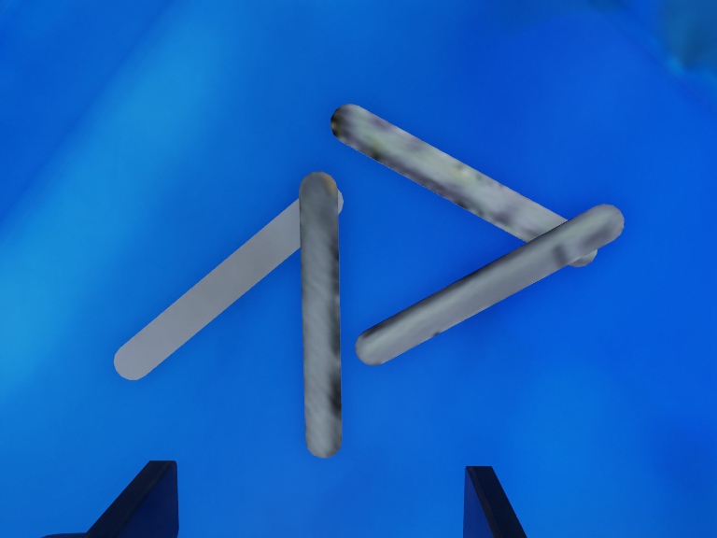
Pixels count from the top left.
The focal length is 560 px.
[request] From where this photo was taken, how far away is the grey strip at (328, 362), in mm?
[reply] about 196mm
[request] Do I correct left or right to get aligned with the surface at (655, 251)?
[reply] right
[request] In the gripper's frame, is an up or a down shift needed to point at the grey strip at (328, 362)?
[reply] up
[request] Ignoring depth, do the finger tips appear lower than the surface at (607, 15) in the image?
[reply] yes
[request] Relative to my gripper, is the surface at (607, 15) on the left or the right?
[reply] right
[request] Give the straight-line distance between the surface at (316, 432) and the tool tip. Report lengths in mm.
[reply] about 45mm
